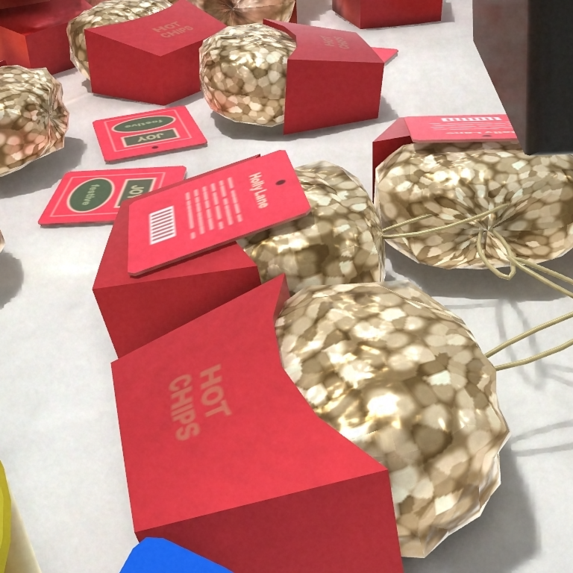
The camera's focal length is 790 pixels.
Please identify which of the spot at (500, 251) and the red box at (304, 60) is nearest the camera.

The spot at (500, 251), by the look of it.

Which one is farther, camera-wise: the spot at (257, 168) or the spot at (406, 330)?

That would be the spot at (257, 168).

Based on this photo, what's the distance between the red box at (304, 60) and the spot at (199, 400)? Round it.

I get 23 centimetres.

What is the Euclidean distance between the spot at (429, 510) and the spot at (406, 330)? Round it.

Straight line: 4 centimetres.

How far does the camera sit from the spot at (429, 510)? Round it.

16 centimetres.

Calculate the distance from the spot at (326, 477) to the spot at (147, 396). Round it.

About 5 centimetres.

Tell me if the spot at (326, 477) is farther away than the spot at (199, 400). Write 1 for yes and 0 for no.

0

